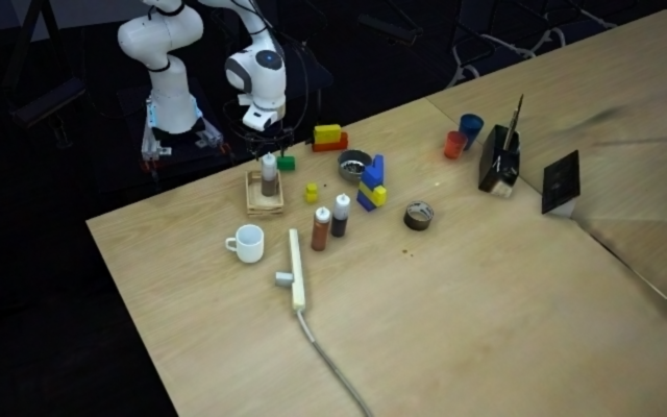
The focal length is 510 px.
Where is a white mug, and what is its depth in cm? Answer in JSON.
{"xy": [244, 238], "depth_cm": 151.6}
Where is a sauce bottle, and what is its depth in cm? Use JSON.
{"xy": [269, 178], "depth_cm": 161.3}
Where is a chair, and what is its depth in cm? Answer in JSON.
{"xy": [471, 22], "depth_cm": 300.4}
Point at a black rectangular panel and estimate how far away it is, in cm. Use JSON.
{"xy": [556, 187], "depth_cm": 178.1}
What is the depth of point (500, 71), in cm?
234.0
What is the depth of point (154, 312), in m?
1.37
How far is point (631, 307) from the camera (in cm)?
154.0
